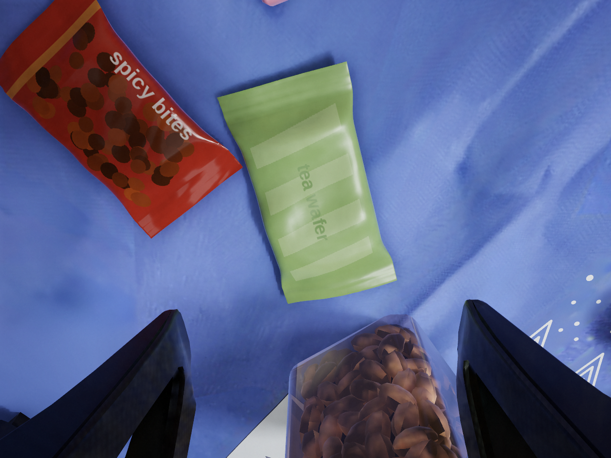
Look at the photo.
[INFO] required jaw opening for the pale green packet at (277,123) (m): 0.048
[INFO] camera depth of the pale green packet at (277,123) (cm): 19.0
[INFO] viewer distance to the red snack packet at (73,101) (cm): 18.3
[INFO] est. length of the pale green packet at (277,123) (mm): 101
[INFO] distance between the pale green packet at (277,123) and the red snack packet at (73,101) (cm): 8.0
